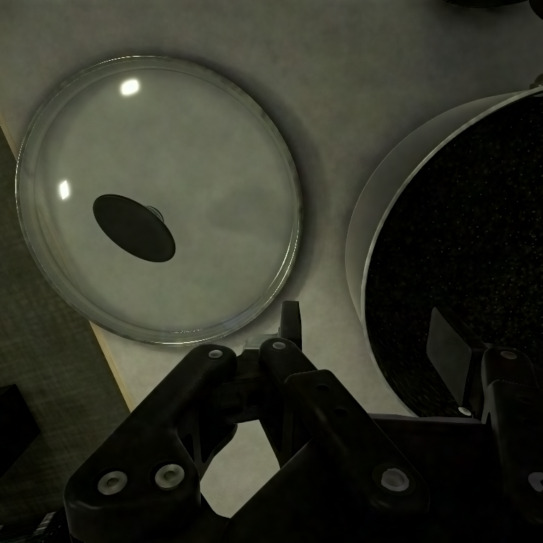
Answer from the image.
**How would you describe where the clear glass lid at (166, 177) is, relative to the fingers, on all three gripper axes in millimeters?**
Left by 122 mm, up by 46 mm and forward by 143 mm

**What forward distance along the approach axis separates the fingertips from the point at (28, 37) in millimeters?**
180 mm

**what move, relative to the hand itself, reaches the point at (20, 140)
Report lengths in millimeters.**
Left by 251 mm, up by 72 mm and forward by 180 mm

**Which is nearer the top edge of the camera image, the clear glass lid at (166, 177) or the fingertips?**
The clear glass lid at (166, 177)

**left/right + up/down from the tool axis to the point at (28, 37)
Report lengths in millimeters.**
Left by 230 mm and up by 145 mm

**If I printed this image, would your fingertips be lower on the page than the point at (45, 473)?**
No

